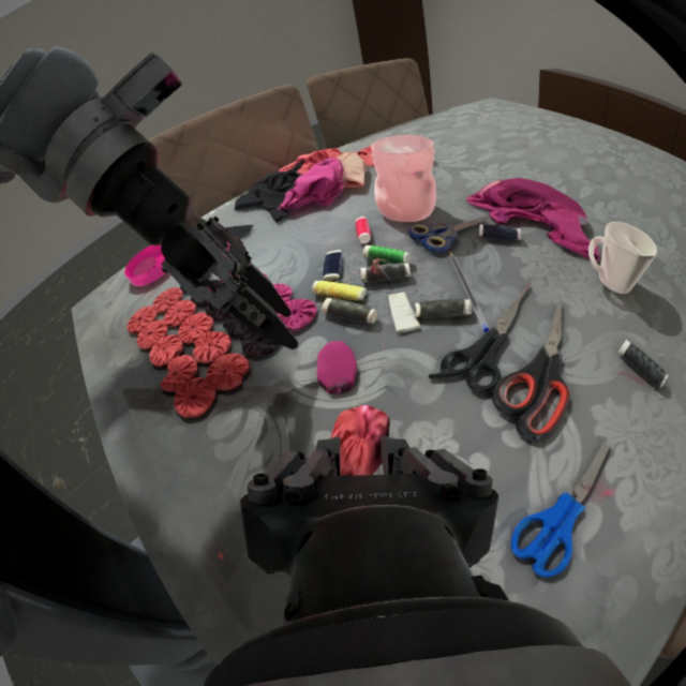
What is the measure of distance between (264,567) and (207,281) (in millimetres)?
187

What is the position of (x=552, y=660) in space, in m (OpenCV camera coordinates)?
(0.023, 0.034, 0.022)

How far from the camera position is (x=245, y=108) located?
64.1cm

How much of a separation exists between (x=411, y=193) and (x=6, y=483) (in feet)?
2.003

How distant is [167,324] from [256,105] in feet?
1.842

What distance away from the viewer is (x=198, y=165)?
63.7 centimetres

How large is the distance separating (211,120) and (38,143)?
55.6 cm

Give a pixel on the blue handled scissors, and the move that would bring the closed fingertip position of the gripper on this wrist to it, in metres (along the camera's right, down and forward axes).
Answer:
(548, 547), offset (0.139, 0.086, -0.033)

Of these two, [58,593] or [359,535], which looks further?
[58,593]

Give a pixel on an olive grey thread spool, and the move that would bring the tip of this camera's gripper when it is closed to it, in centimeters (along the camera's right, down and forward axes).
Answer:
[462, 304], offset (11.4, -10.3, 12.2)

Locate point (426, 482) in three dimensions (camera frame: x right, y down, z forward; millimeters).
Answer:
(32, 54, 126)

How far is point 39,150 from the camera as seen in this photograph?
0.557 ft

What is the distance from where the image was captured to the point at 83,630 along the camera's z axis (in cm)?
20.4

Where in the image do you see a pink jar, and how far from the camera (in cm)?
(398, 158), 41.1 cm

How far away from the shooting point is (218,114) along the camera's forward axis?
24.16 inches

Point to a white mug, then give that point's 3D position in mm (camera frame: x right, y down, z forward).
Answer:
(622, 267), at (324, -88, 310)

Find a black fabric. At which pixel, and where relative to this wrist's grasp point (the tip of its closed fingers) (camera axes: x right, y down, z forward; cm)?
[272, 198], offset (-14.1, -33.1, 37.6)

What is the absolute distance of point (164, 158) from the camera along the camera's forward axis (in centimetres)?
58.5

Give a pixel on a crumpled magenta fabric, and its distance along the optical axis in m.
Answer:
(557,213), 0.426 m

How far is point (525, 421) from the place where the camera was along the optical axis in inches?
10.36

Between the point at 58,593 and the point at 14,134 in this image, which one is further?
the point at 58,593

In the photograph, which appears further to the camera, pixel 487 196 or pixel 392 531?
pixel 487 196

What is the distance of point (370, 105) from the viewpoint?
0.837m
